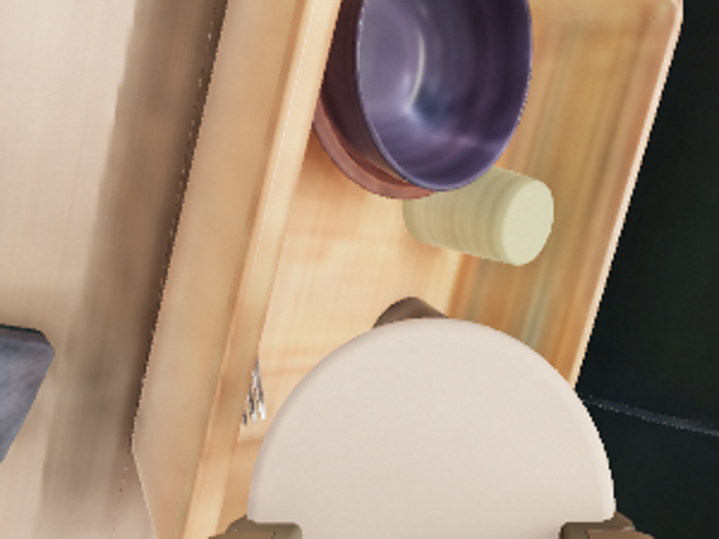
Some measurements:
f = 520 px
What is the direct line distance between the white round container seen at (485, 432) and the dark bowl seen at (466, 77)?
In the real scene, the white round container seen at (485, 432) and the dark bowl seen at (466, 77) are separated by 30.9 cm, point to point.

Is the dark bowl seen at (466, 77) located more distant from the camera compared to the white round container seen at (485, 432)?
Yes.

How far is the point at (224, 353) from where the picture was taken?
Seen from the camera, the point at (224, 353) lies at a depth of 19.7 cm.

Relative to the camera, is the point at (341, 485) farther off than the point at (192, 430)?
No.

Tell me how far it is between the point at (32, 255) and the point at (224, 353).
From the point at (32, 255) to the point at (224, 353) it is 13.4 cm.

